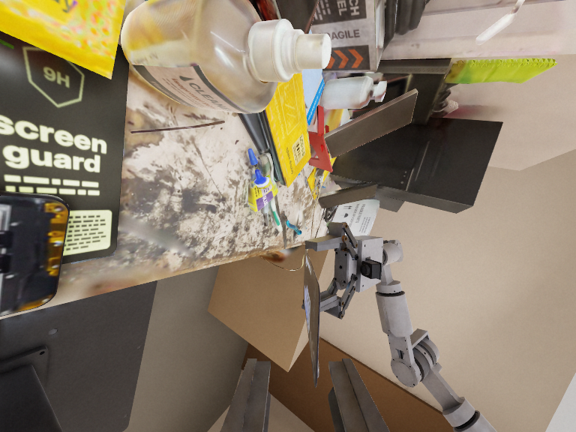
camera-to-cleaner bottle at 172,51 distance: 10.7 centimeters
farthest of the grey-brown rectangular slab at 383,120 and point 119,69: the grey-brown rectangular slab at 383,120
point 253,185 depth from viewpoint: 27.3 centimeters
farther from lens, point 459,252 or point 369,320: point 369,320
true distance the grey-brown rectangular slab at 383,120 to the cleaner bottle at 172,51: 33.8 centimeters
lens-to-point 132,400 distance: 60.1 centimeters
